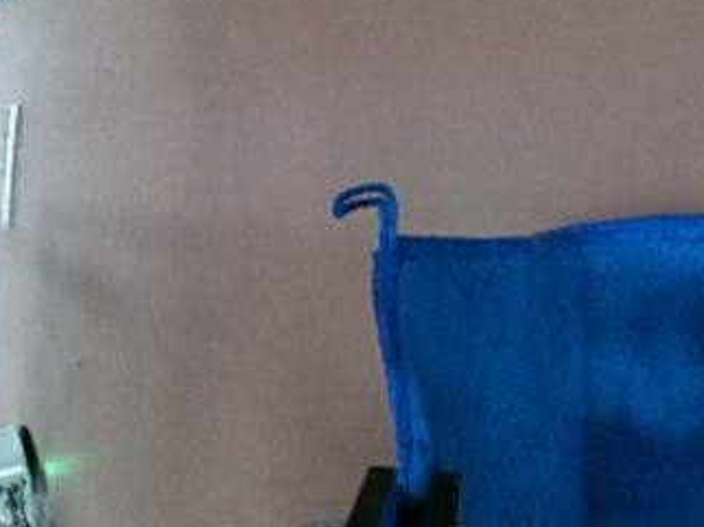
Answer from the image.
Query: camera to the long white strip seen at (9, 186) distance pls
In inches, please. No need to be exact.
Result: The long white strip seen at (9, 186) sits about 45 in away.
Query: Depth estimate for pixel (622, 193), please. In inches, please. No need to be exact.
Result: About 10 in from the camera.
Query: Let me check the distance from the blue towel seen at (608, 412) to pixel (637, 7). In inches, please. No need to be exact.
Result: approx 7 in
